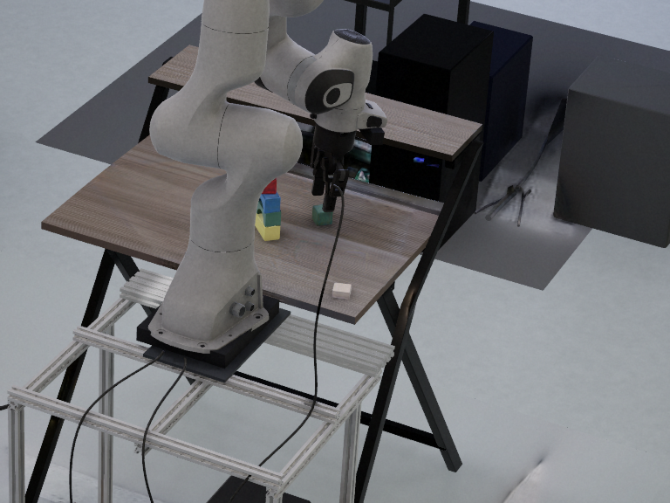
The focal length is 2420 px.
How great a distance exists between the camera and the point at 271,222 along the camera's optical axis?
4.428 m

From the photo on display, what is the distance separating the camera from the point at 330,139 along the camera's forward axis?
4394mm

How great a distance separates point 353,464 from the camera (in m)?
4.146

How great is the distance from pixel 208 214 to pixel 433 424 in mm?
1002

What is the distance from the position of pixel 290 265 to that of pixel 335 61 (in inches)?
15.03

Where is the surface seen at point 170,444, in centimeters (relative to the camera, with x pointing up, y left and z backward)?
(-30.9, 26.4, -389.2)

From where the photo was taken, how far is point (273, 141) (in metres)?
3.968

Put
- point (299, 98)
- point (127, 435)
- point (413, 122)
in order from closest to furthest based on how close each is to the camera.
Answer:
1. point (127, 435)
2. point (299, 98)
3. point (413, 122)

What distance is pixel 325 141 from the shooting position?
14.434ft

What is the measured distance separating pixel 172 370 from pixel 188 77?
807 millimetres

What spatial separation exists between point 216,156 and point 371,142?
49.5cm

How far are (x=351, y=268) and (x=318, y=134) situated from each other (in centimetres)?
25.2

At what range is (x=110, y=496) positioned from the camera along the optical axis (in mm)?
4447

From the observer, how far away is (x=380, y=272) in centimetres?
437.3

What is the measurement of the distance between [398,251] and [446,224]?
12.0cm

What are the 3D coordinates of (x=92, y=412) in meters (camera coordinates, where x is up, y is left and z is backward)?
(-0.263, 0.395, -3.955)

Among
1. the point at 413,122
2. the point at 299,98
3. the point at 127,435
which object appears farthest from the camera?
the point at 413,122

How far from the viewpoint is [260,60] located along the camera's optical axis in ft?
12.970

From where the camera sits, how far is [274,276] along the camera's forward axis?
14.246 feet

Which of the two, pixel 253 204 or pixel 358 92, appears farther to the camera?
pixel 358 92

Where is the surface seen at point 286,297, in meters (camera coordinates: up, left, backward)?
(-0.081, 0.086, -4.286)

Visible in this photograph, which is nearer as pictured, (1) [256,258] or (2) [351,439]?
(2) [351,439]

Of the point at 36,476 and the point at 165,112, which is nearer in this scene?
the point at 165,112
